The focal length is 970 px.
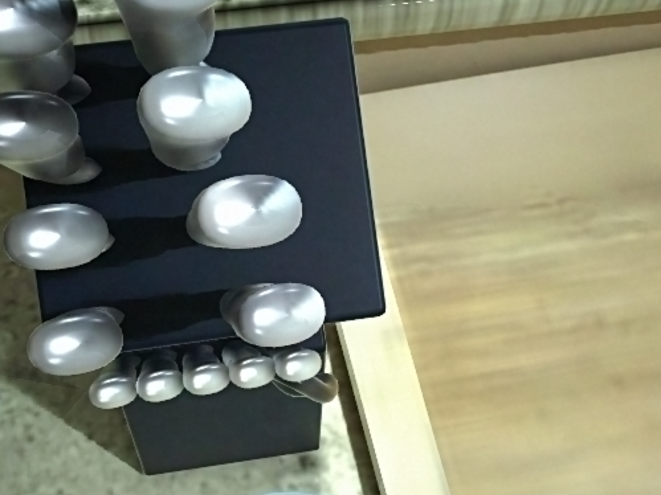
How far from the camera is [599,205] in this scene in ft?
1.855

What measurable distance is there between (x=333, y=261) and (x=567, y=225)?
237mm

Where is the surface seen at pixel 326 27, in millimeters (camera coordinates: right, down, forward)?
(-2, -83, 363)

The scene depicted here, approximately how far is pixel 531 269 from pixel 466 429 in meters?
0.105

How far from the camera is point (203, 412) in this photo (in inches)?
17.00

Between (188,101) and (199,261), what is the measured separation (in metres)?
0.139

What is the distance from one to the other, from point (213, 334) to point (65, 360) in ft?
0.375

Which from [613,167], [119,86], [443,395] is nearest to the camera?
[119,86]

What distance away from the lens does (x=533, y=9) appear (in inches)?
21.39

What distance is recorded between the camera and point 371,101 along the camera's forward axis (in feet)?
1.976

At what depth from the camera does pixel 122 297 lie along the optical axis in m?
0.353

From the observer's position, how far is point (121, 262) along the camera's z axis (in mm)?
353

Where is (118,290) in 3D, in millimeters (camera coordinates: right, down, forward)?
(-78, 16, 352)

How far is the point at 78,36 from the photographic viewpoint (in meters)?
0.503

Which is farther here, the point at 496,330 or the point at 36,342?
the point at 496,330

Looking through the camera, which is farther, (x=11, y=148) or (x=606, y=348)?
(x=606, y=348)

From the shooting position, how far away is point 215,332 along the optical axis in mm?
357
